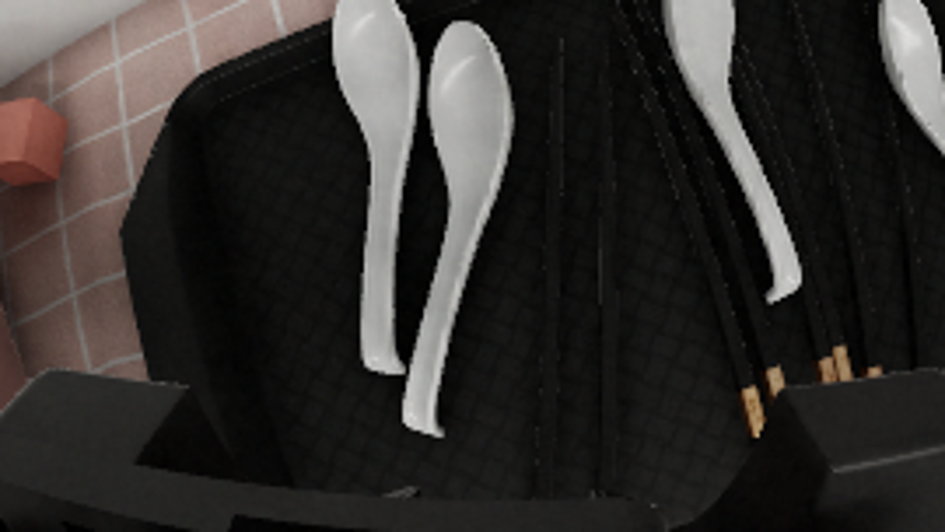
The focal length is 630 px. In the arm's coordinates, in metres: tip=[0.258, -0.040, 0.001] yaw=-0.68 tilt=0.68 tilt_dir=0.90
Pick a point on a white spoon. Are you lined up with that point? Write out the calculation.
White spoon: at (372, 89)
Spot straight below the gripper: (510, 464)
Gap right in the picture: about -0.060 m
Gap up in the picture: about 0.154 m
Picture right, in the arm's axes = (cos(yaw), sin(yaw)) = (cos(-0.68), sin(-0.68)) = (0.778, -0.629)
Picture up, in the arm's axes = (-sin(yaw), cos(yaw)) = (0.629, 0.778)
Move = gap right * picture right + gap up * picture up = -0.060 * (0.778, -0.629) + 0.154 * (0.629, 0.778) = (0.050, 0.158) m
Goal = tip + move = (0.258, -0.040) + (0.050, 0.158) = (0.308, 0.118) m
Length of the move = sqrt(0.050^2 + 0.158^2) = 0.166 m
Lined up (within 0.02 m)? 0.166 >= 0.02, so no
